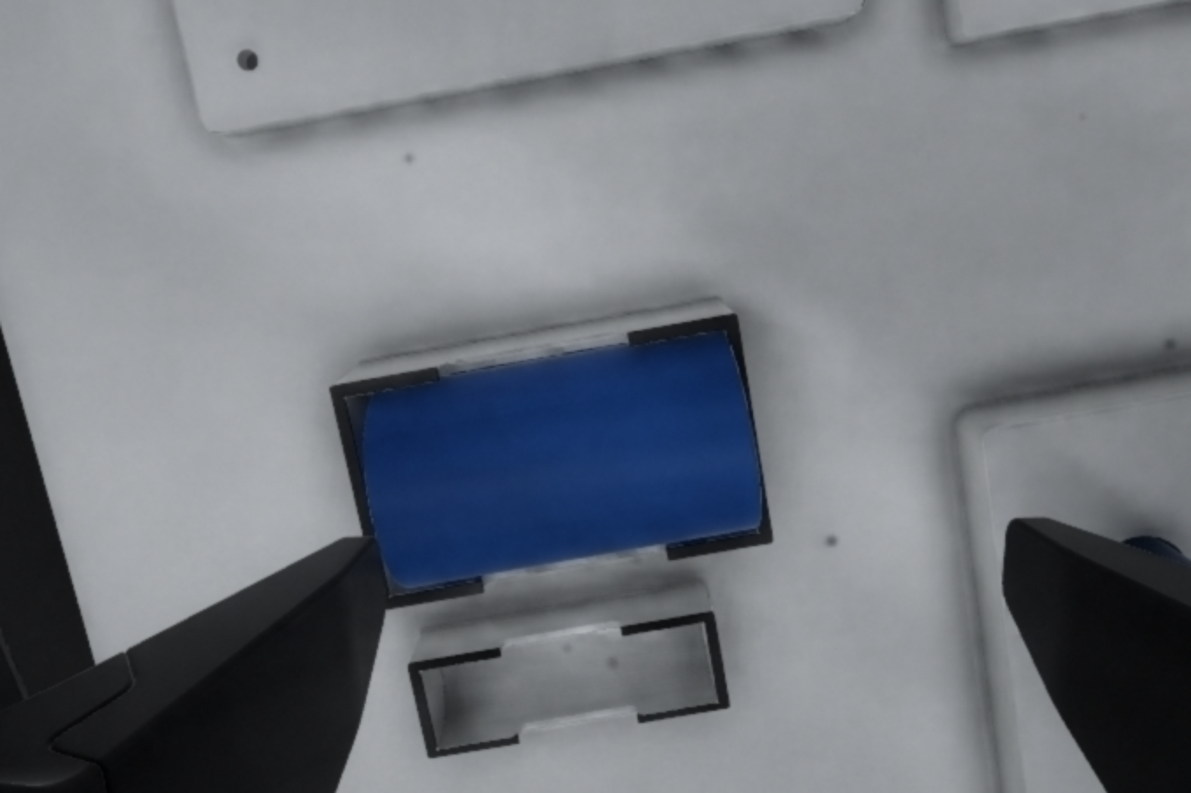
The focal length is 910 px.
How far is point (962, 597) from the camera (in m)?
0.172
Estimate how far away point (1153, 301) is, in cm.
16.4
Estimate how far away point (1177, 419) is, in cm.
15.3
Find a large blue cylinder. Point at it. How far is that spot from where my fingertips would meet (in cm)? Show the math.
Where the fingertips would meet: at (691, 570), depth ≈ 11.0 cm
Large blue cylinder: at (498, 480), depth ≈ 13.5 cm
Ahead = object depth - fingertip depth = 13.5 - 11.0 = 2.5 cm
Right of the fingertips ≈ -2.6 cm
Down from the fingertips ≈ -0.6 cm
Total distance = √(ahead² + right² + down²) = √(2.5² + (-2.6)² + (-0.6)²) = 3.7 cm
